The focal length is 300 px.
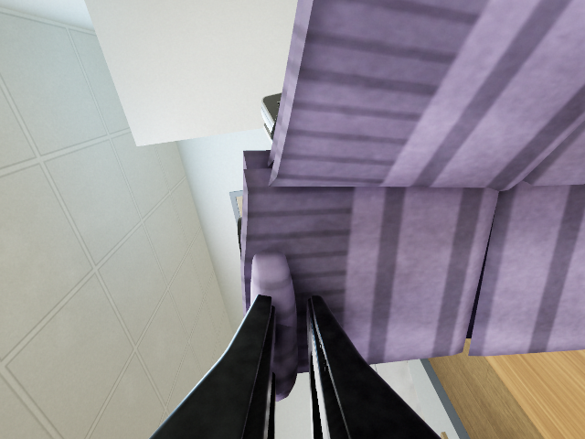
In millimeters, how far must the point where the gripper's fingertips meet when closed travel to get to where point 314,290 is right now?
15

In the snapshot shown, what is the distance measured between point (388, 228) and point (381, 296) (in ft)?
0.083

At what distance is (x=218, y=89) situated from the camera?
4.517 ft

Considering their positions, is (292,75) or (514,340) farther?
(514,340)

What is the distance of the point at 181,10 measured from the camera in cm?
124.2

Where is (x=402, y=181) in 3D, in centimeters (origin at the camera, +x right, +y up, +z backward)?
(3.3, 1.1, -8.8)

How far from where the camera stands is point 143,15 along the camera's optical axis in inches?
48.97

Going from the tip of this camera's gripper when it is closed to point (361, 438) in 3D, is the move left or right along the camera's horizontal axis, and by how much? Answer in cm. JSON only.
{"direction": "right", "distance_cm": 1.6}

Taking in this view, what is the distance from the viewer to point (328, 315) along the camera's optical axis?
80 millimetres

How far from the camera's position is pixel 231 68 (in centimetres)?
134.2

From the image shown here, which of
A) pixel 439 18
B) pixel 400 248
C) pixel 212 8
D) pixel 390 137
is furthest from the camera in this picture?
pixel 212 8

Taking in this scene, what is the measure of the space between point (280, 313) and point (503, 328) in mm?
89

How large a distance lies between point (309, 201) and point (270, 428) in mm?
60

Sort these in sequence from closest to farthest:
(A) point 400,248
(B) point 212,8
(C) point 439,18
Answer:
(C) point 439,18 → (A) point 400,248 → (B) point 212,8

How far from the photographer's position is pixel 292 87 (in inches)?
2.44

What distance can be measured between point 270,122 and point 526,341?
248mm

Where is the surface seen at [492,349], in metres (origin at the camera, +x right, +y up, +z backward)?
(0.077, -0.050, -0.115)

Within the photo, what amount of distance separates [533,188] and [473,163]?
0.097ft

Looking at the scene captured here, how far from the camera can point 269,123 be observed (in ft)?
0.948

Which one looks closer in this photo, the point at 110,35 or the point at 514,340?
the point at 514,340

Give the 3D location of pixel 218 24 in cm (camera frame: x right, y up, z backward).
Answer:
(-31.8, 83.4, -126.8)

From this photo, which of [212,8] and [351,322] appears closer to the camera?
[351,322]

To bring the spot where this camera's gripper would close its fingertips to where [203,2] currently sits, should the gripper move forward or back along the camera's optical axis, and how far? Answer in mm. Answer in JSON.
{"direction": "forward", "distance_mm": 1136}

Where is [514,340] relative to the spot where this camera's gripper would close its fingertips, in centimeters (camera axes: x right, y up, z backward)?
(9.1, -1.7, -1.6)

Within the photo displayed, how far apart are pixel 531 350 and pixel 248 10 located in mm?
1495

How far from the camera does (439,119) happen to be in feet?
0.235

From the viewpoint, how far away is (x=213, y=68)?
133.9 cm
